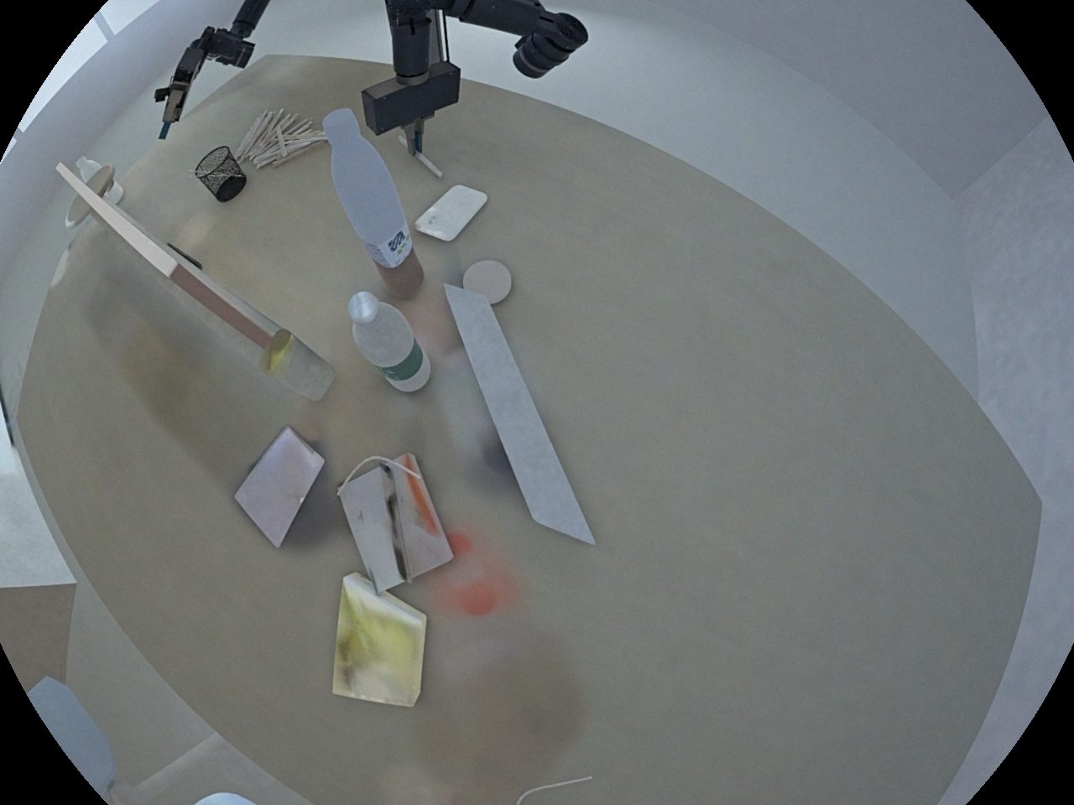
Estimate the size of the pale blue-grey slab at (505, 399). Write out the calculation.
True size ≈ 35.6 cm
Edge pixels: (456, 286), (565, 534)
Apparent size = √((565 − 456)² + (534 − 286)²) = 271 px
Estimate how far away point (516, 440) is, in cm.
49.4
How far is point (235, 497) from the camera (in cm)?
49.1
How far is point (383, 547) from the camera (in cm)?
46.4
